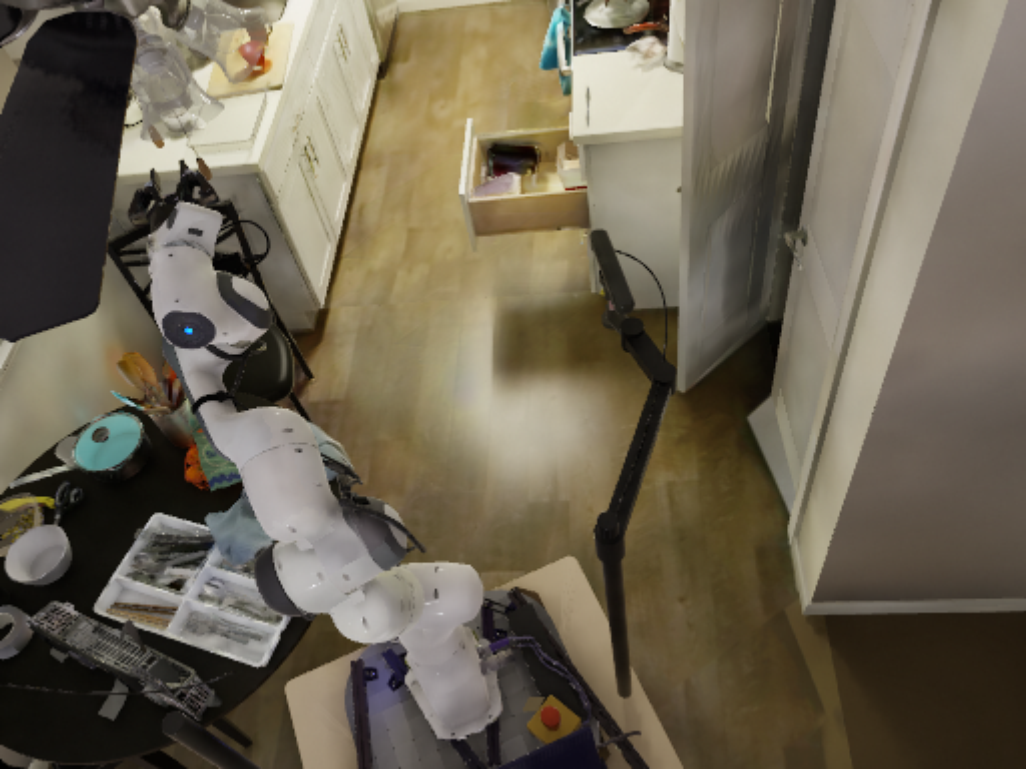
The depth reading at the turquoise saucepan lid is 241 centimetres.
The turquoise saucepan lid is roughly 20 centimetres across.
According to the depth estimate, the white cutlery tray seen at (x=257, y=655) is 206 centimetres from the camera.
